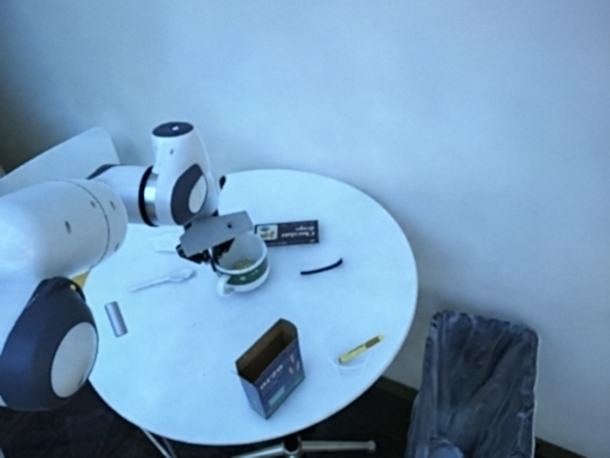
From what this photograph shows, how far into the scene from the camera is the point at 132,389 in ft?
3.179

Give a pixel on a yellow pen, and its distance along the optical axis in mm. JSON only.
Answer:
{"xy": [376, 341], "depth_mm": 882}

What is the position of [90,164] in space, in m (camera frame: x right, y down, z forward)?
(-0.693, -0.208, 1.629)

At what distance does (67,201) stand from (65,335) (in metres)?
0.153

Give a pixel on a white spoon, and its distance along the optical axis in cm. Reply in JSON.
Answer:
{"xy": [173, 277], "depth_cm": 115.7}

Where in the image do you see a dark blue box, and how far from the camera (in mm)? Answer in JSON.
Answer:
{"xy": [275, 349], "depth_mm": 897}

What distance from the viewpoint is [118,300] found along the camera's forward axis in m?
1.132

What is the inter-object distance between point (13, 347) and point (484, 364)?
4.196ft

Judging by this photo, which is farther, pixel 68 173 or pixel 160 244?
pixel 68 173

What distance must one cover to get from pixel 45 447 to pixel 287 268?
1520 mm

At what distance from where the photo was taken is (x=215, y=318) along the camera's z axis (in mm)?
1070

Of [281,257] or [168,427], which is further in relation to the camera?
[281,257]

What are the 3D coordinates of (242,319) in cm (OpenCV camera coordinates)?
(-13.1, 18.9, 106.1)

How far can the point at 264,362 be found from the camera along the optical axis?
2.903ft

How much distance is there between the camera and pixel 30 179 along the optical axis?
152.0 centimetres

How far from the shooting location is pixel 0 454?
473 mm

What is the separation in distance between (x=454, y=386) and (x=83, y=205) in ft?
4.369

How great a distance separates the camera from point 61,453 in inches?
77.90

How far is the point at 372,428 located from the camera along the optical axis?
6.325 feet

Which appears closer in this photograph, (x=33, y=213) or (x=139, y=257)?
(x=33, y=213)

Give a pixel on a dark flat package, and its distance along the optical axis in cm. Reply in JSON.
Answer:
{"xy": [311, 231], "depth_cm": 119.8}
